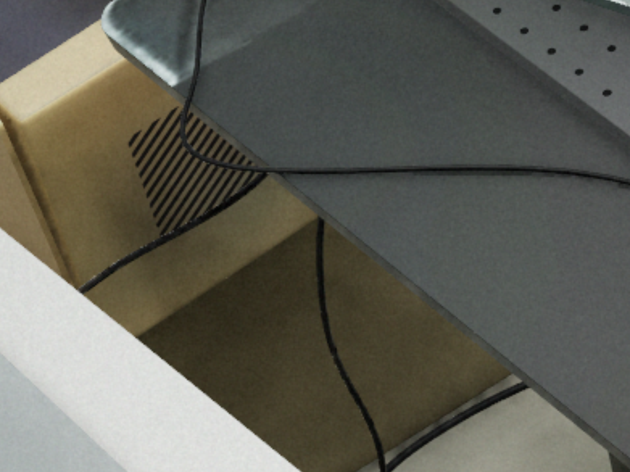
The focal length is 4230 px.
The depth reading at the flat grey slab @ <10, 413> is 2.51m.
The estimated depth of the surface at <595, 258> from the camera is 2.41m.
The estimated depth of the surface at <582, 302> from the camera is 2.39m.
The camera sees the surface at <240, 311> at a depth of 3.19m.
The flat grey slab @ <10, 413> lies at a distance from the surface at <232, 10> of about 0.29m.
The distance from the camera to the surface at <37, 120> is 2.88m.
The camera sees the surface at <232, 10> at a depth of 2.60m.
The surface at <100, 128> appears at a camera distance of 2.92m.
